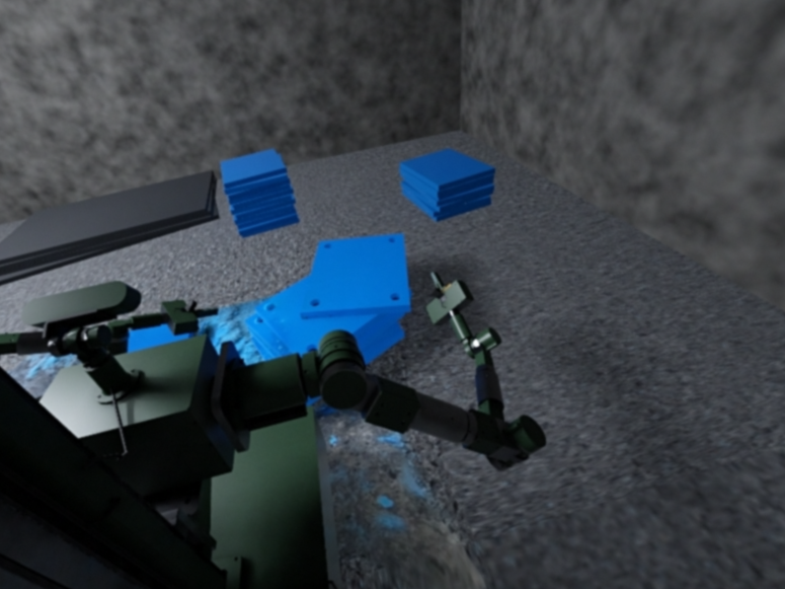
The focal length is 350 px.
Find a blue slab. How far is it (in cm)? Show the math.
Pixel: (365, 270)
Edges: (309, 281), (406, 272)
Span in the image = sqrt((406 - 309)^2 + (281 - 272)^2) = 97 px
Physical span ≈ 41.3 cm
Depth = focal length * physical span / span in the image = 350 * 41.3 / 97 = 149.0 cm
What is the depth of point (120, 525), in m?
0.440
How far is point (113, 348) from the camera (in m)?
1.021
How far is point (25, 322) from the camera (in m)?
0.526
